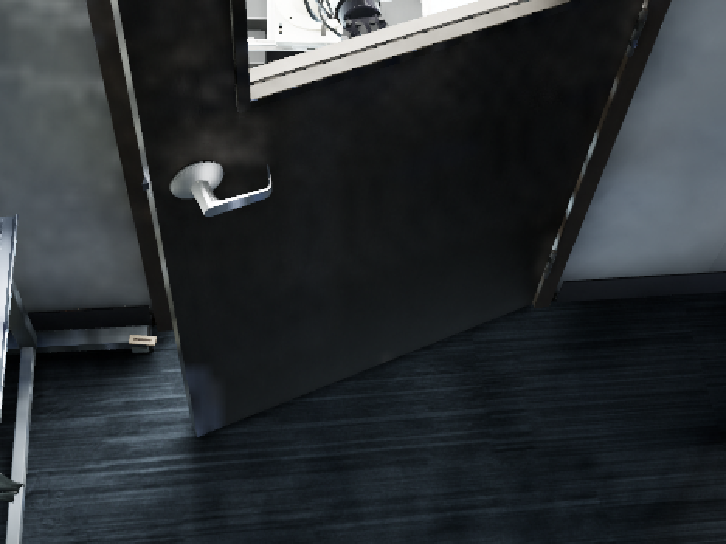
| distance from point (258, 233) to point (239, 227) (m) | 0.05 |
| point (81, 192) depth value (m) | 2.32 |
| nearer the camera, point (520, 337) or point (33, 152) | point (33, 152) |
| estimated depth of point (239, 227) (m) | 2.01 |
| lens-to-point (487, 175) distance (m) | 2.24 |
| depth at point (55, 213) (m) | 2.37 |
